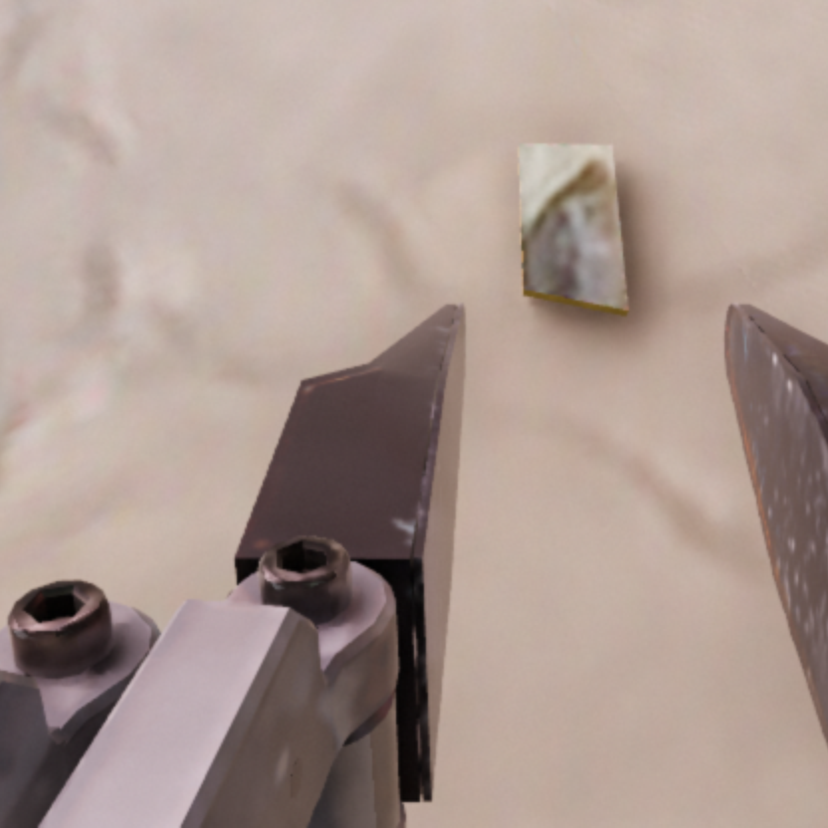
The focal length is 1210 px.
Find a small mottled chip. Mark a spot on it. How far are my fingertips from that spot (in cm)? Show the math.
Where the fingertips would meet: at (595, 327), depth ≈ 13.5 cm
Small mottled chip: at (564, 227), depth ≈ 16.7 cm
Ahead = object depth - fingertip depth = 16.7 - 13.5 = 3.2 cm
Right of the fingertips ≈ -0.2 cm
Down from the fingertips ≈ -1.4 cm
Distance = sqrt(ahead^2 + right^2 + down^2) = sqrt(3.2^2 + (-0.2)^2 + (-1.4)^2) = 3.5 cm
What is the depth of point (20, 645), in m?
0.063
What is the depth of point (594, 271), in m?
0.166
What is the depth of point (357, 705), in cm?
6.8
